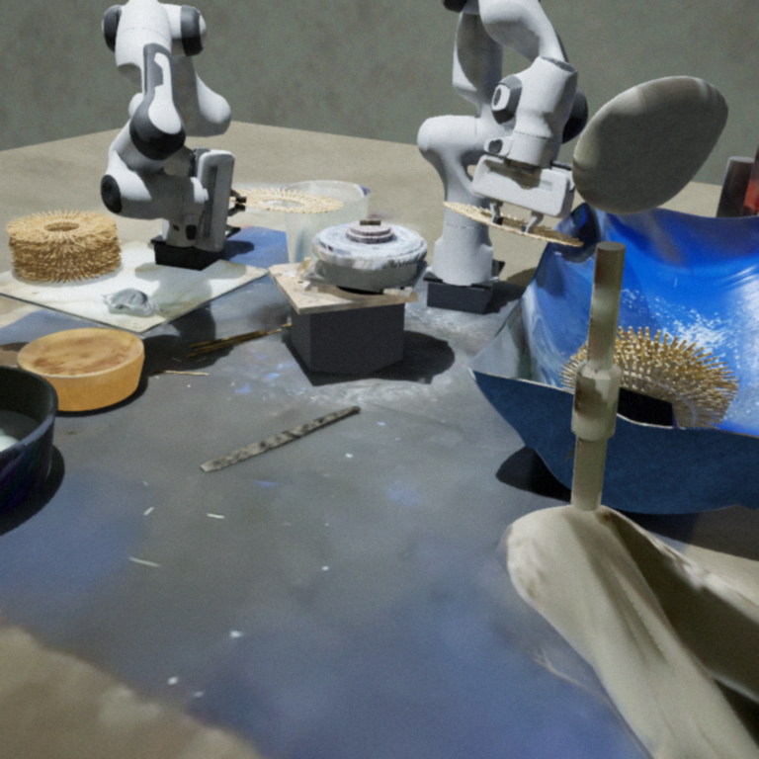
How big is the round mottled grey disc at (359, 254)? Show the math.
Actual span ~ 23.9 cm
Edges: (312, 242), (423, 271)
Span in the image = sqrt((423 - 312)**2 + (271 - 242)**2) = 115 px
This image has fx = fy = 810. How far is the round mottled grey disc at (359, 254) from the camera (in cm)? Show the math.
Depth = focal length * actual span / span in the image = 810 * 23.9 / 115 = 168.3 cm
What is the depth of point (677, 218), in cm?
178.7
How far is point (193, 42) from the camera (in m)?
1.742
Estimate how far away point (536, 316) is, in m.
1.510
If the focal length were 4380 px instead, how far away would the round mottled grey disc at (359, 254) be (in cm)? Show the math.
Depth = focal length * actual span / span in the image = 4380 * 23.9 / 115 = 910.3 cm
